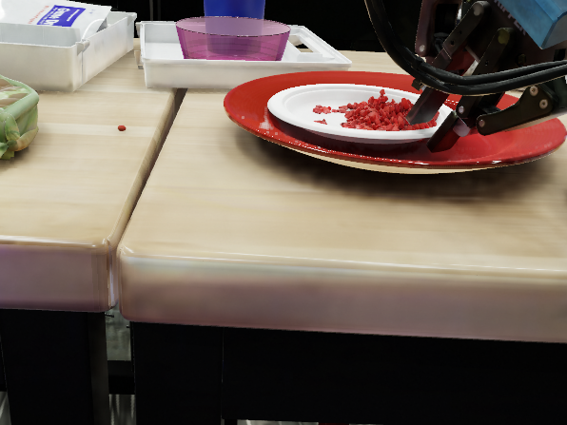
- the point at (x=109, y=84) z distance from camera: 26.1 inches.
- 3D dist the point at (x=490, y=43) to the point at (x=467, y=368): 7.7 inches.
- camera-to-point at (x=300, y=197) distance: 16.9 inches.
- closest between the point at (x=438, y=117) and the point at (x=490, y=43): The point at (x=490, y=43).
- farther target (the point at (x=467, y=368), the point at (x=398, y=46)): The point at (x=467, y=368).
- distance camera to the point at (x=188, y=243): 14.2 inches.
